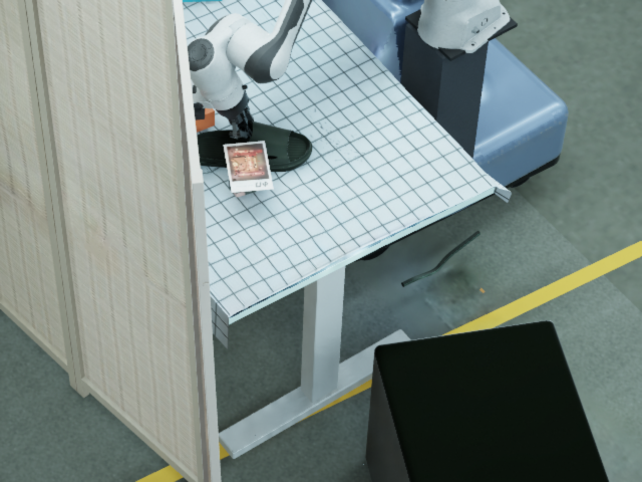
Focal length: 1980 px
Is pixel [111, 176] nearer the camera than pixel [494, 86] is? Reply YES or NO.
YES.

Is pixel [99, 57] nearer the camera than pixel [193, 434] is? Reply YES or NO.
YES.

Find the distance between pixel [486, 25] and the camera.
464 cm.

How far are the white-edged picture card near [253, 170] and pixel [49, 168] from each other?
44 cm.

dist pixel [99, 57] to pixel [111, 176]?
34 cm.

